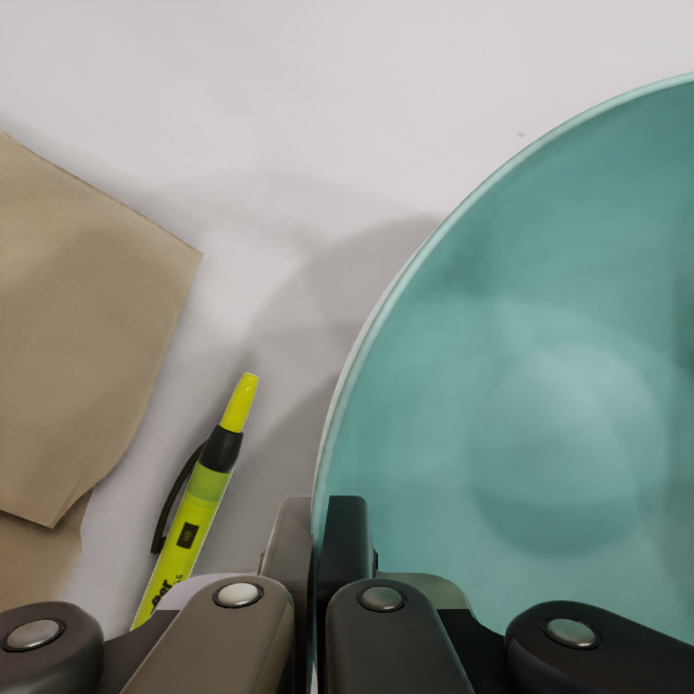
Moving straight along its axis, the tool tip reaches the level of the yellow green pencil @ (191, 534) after 0.073 m.
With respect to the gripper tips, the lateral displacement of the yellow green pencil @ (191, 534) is 0.049 m to the left.
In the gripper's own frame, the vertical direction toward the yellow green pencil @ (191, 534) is down.
